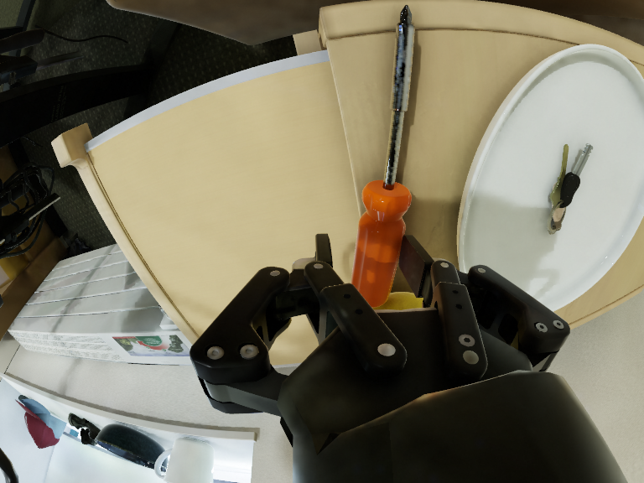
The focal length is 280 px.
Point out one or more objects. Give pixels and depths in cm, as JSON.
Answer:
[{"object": "bowl", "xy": [142, 445], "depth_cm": 37.9}, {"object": "keys", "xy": [563, 191], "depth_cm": 15.7}, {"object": "white mug", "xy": [190, 452], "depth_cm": 35.7}, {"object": "orange screwdriver", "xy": [373, 267], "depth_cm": 17.3}]

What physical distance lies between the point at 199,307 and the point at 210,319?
0.022 meters

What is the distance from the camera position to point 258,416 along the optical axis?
417 mm

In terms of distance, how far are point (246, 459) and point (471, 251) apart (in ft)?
2.122

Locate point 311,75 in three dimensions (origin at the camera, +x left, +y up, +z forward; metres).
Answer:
(0.007, 0.110, 0.164)

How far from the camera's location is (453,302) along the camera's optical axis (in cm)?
8.9

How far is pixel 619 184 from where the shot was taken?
0.156 m

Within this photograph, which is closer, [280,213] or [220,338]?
[220,338]

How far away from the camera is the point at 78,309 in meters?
0.571

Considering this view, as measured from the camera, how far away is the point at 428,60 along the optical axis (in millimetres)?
127

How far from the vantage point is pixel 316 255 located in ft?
0.455

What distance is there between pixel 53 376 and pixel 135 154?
92.5cm

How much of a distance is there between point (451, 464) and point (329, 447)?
0.024m

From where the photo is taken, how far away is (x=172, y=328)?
45.8cm

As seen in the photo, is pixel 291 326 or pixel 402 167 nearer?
pixel 402 167

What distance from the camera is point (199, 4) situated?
0.205 m

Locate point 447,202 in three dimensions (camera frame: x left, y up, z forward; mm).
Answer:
(-87, 27, 180)

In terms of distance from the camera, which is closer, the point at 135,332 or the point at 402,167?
the point at 402,167
